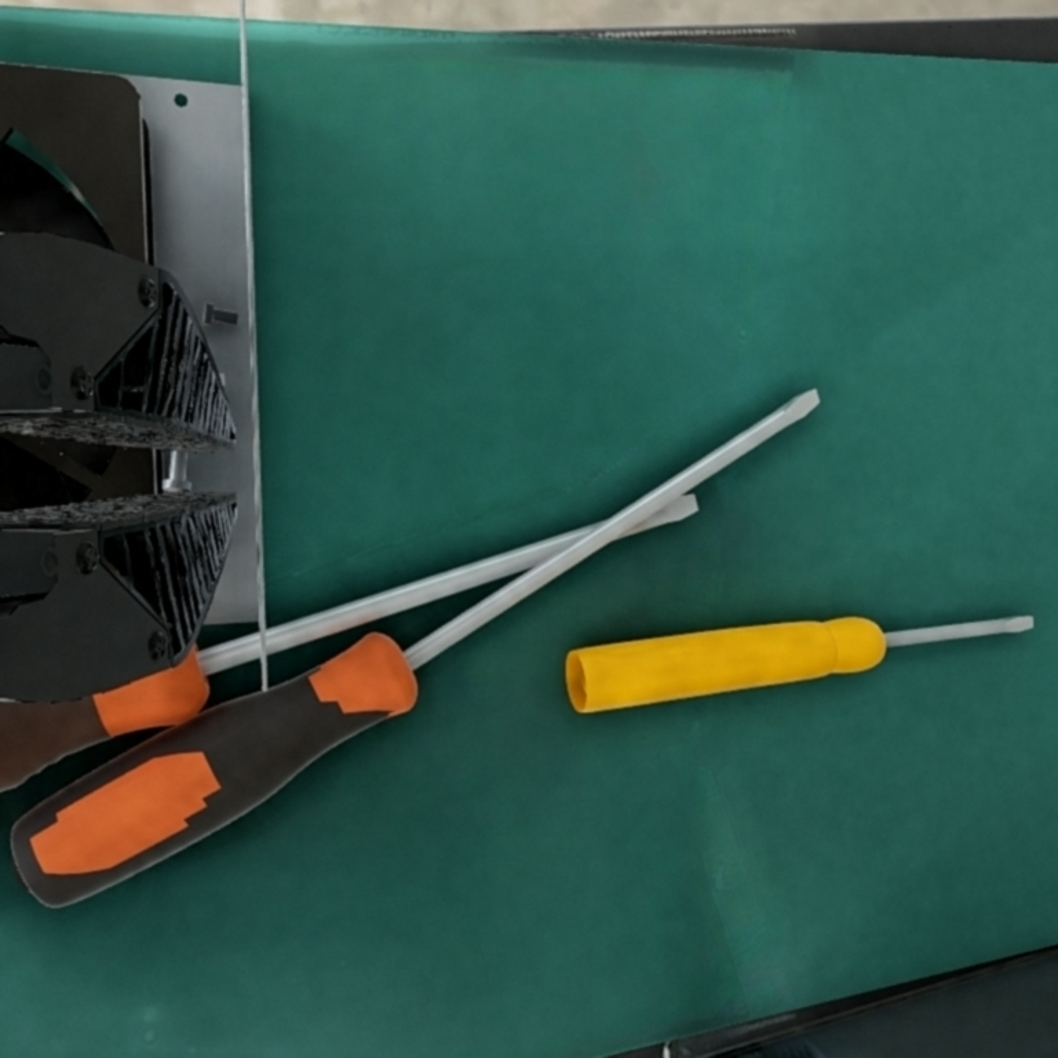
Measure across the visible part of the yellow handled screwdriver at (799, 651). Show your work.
True size ~ 1.7 cm
Edge pixels: (795, 622), (803, 678)
Size in pixels = sqrt((803 - 795)**2 + (678 - 622)**2) = 57 px
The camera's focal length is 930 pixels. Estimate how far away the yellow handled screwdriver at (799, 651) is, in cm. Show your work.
Depth = focal length * true size / size in pixels = 930 * 1.7 / 57 = 27.7 cm
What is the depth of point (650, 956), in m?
0.292
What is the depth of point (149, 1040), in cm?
25.0
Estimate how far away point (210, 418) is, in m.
0.175
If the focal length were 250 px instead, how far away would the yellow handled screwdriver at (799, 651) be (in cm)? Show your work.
Depth = focal length * true size / size in pixels = 250 * 1.7 / 57 = 7.5 cm
